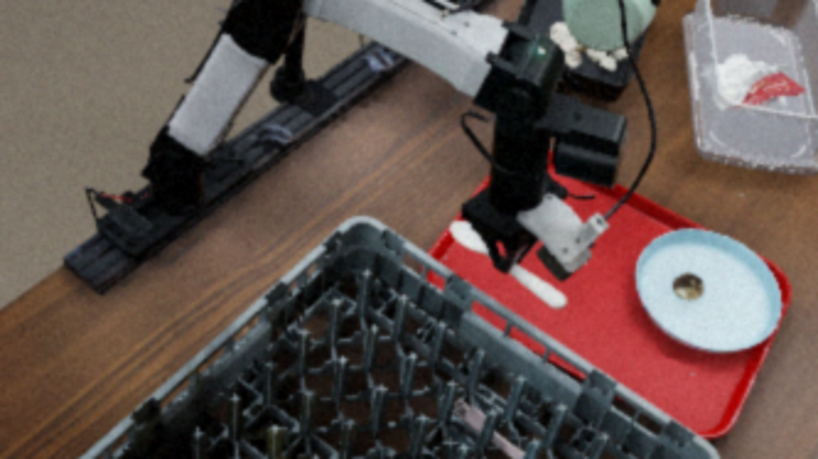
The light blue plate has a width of eighteen centimetres.
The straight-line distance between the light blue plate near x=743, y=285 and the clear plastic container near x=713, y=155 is twenty-three centimetres.
